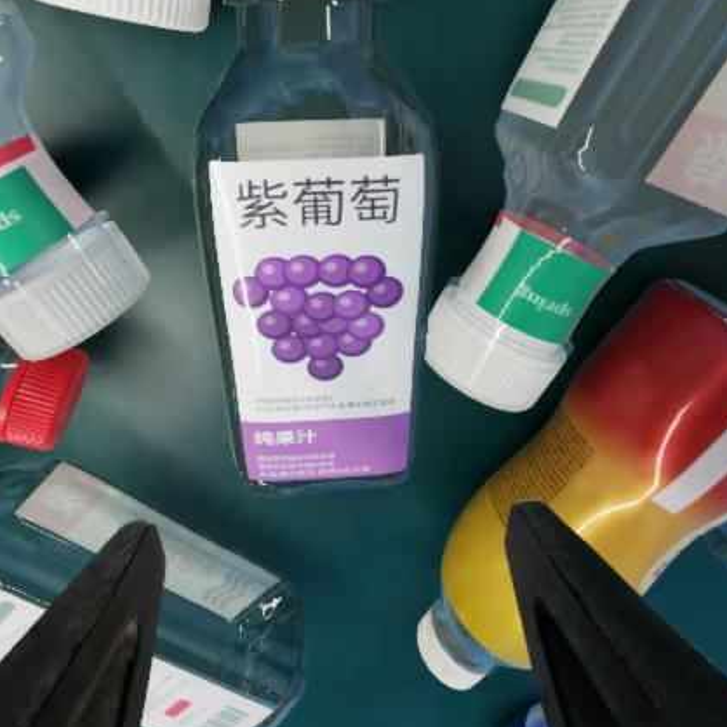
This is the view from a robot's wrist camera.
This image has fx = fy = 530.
Question: Do the fingers need to come up or go down in the wrist cam's view to aim at the plastic bottle seen at x=322, y=233?
Answer: up

Question: Fingertips to the spot at x=213, y=473, what's the distance (centimeters)? Digits only.
Answer: 14.3

Question: If I wanted my jaws lined up with the plastic bottle seen at x=322, y=233, how far would I slide sideways (centimeters)?
Answer: left by 0.2

Question: What is the remaining forward travel for the fingers to reach the plastic bottle seen at x=322, y=233 (centimeters)? Digits only.
Answer: 4.8

